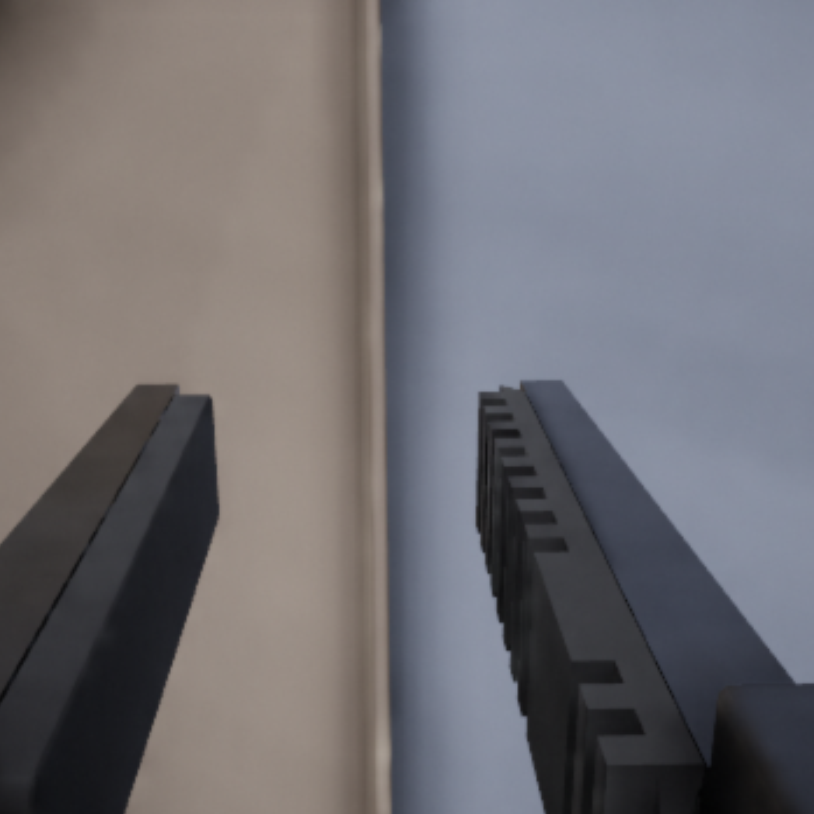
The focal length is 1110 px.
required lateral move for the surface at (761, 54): Right.
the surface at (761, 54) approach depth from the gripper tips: 0.08 m.
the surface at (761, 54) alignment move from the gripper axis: Right 0.06 m; up 0.03 m.
